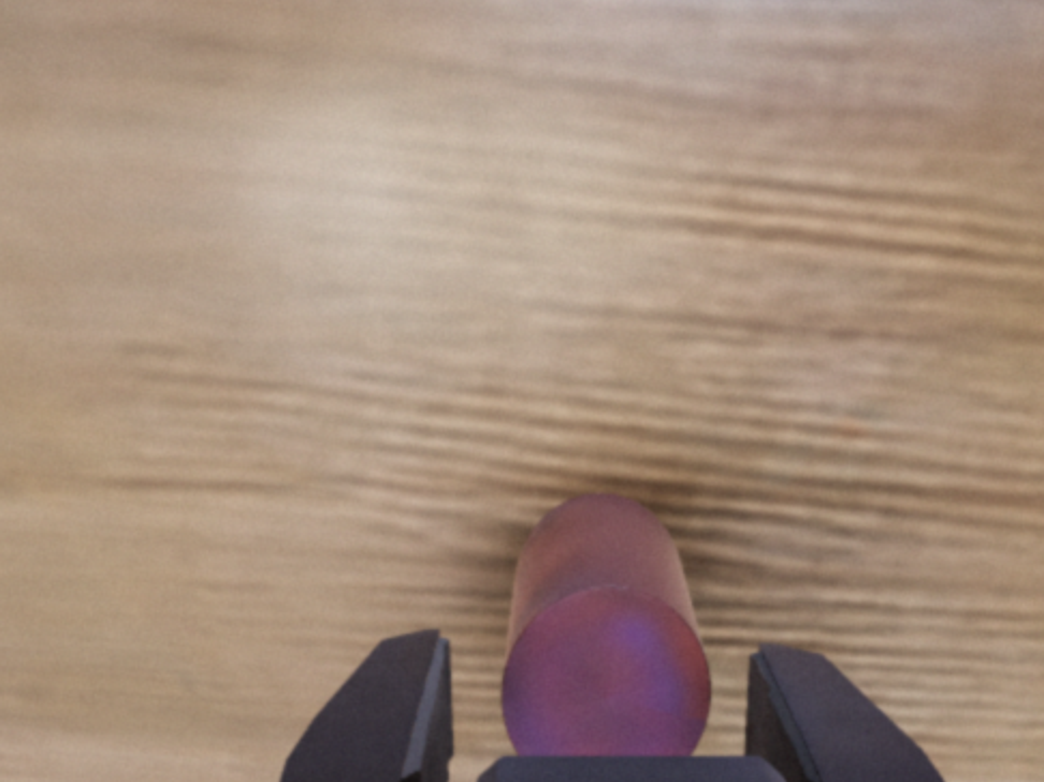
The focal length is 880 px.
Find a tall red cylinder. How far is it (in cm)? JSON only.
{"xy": [585, 604], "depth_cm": 14.5}
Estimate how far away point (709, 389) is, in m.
0.179
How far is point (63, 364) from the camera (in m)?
0.177
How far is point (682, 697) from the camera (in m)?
0.149
